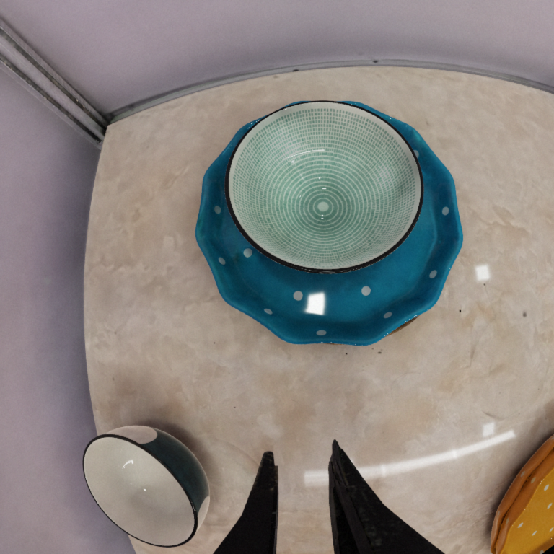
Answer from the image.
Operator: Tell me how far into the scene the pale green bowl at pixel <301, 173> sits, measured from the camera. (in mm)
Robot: 190 millimeters
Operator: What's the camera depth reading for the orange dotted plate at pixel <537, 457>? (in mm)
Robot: 146 millimeters
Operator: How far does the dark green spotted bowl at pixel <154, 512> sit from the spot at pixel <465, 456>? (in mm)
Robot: 297 millimeters
